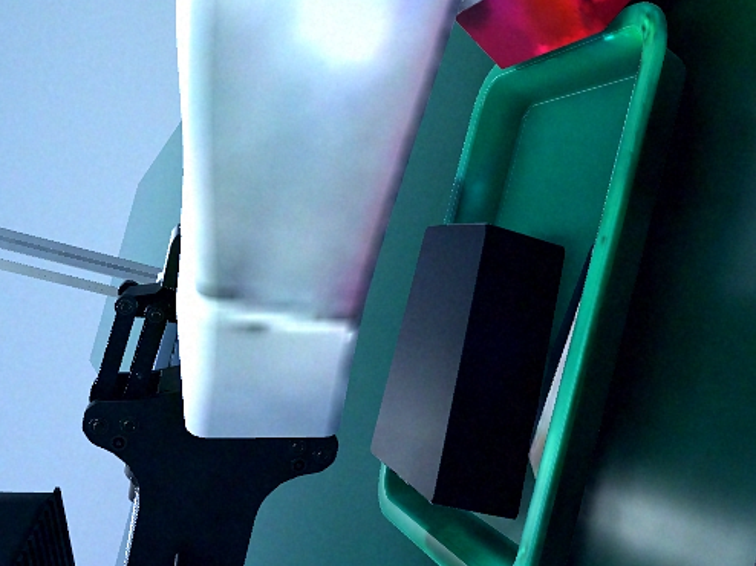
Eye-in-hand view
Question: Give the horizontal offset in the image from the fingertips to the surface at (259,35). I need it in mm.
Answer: Left: 42 mm

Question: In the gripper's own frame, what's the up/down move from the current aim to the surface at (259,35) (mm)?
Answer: Up: 15 mm

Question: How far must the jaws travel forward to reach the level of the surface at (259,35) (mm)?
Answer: 160 mm

